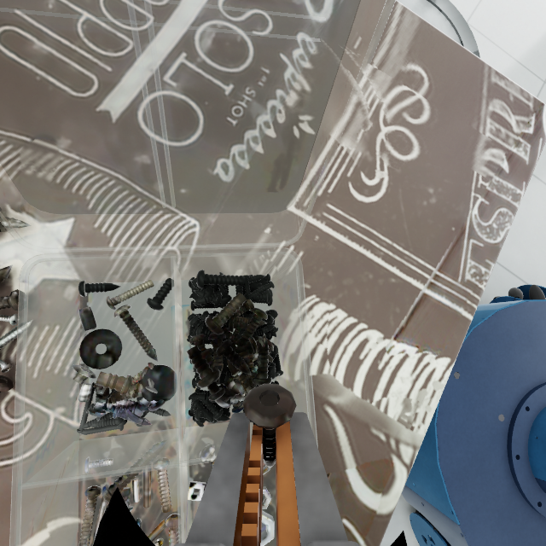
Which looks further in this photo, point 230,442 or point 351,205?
point 351,205

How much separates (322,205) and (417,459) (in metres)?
0.69

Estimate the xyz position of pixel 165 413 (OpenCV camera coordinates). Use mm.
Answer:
(-40, 53, 133)

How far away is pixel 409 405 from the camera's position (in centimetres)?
15.8

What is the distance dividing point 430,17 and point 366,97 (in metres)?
0.72

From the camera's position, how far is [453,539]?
651 mm

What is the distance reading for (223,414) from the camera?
0.13m

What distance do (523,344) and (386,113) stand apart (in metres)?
0.69

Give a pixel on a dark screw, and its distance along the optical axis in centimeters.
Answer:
(234, 358), 12.8 centimeters

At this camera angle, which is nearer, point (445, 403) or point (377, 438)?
point (377, 438)

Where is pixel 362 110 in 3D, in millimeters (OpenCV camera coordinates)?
(45, -82, 178)

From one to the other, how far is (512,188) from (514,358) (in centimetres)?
62.3

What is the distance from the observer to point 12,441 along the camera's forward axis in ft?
0.42

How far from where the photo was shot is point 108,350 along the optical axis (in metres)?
0.13

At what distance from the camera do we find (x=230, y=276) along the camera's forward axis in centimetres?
13.4

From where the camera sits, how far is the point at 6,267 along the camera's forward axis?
0.13 meters

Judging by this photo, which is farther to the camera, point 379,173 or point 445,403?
point 445,403

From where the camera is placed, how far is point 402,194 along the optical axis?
17.5 centimetres
